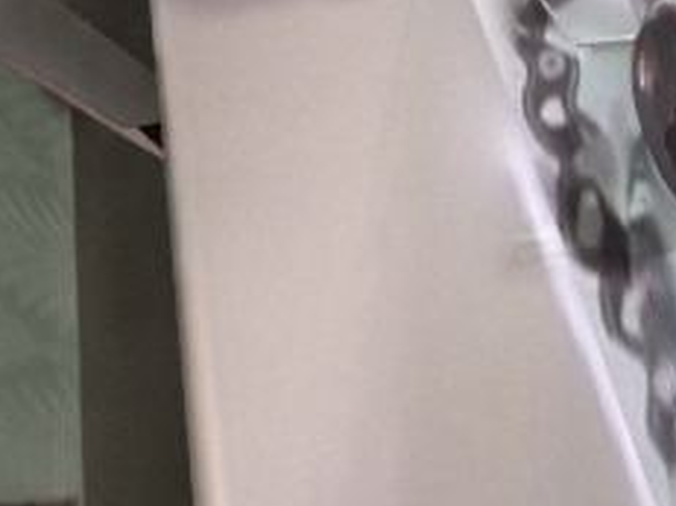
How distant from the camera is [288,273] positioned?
582 mm

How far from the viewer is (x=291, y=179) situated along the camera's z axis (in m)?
0.606

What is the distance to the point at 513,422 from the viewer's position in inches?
19.94

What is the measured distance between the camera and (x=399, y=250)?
1.855ft

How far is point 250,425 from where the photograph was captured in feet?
1.820

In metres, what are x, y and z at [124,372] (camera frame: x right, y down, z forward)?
(-0.181, 0.106, 0.821)

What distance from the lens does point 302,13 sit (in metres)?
0.653

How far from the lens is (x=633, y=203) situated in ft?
1.729

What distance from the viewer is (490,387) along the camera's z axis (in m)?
0.518

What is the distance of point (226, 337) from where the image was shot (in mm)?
579
